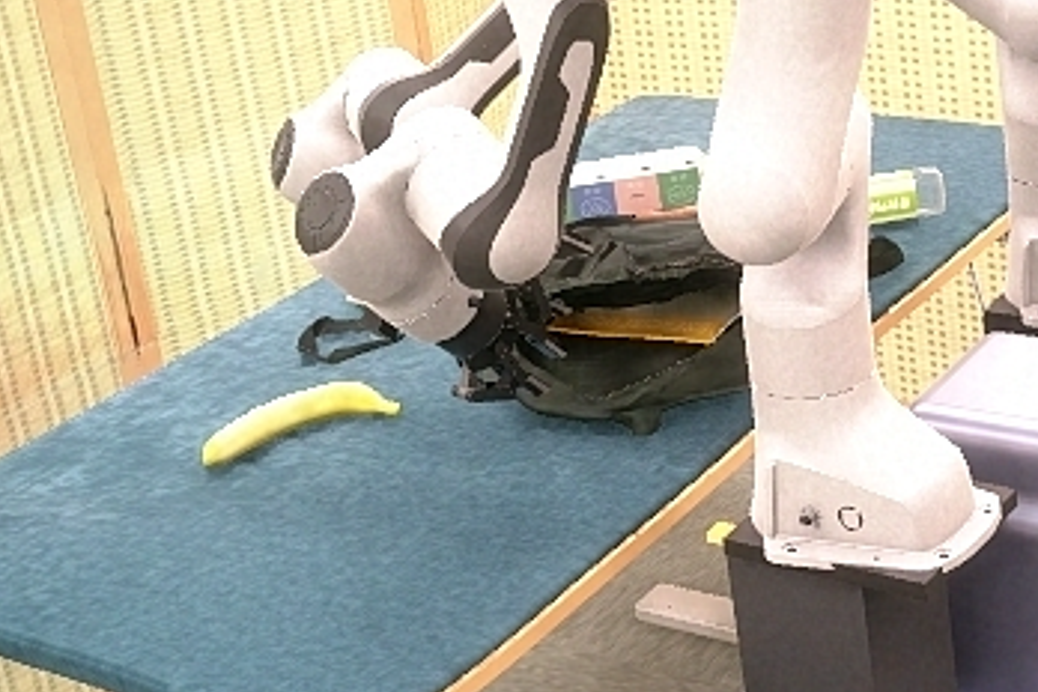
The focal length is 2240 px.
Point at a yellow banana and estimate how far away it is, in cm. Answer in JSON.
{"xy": [278, 425], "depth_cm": 228.8}
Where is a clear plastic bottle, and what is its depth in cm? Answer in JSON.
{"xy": [896, 207], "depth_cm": 262.2}
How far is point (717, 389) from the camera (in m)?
2.25
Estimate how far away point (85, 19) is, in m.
2.96
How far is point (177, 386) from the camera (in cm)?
245.5
